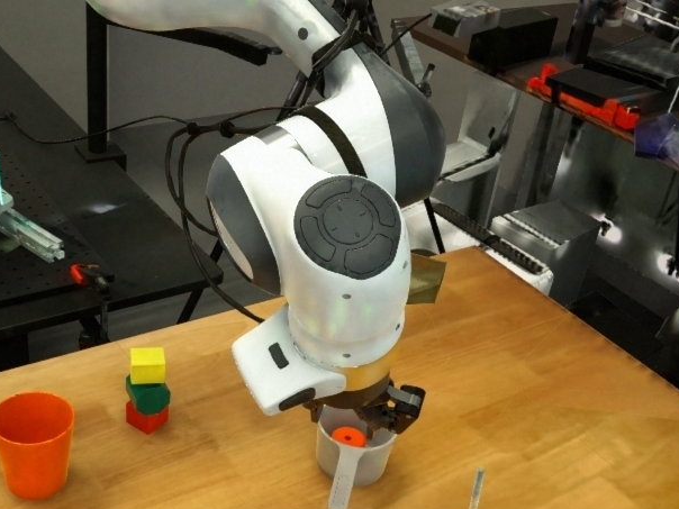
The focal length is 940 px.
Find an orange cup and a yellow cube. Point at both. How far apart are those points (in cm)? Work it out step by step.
Orange cup: at (27, 423), depth ~ 93.2 cm
Yellow cube: at (152, 361), depth ~ 96.9 cm
Difference in the image plane ~ 13.1 cm
Depth difference = 96.9 - 93.2 = 3.7 cm
Straight-line distance = sqrt(difference in the image plane**2 + depth difference**2) = sqrt(13.1**2 + 3.7**2) = 13.6 cm
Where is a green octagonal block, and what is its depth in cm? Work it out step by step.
Position in the image: (143, 401)
Opposite edges: (127, 392), (169, 402)
Size in pixels = sqrt((169 - 127)**2 + (402 - 392)**2) = 43 px
Real size ~ 4.6 cm
Depth = focal length * real size / size in pixels = 940 * 4.6 / 43 = 100.6 cm
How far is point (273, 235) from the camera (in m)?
0.633
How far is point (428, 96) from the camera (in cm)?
117.5
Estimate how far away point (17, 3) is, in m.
2.403
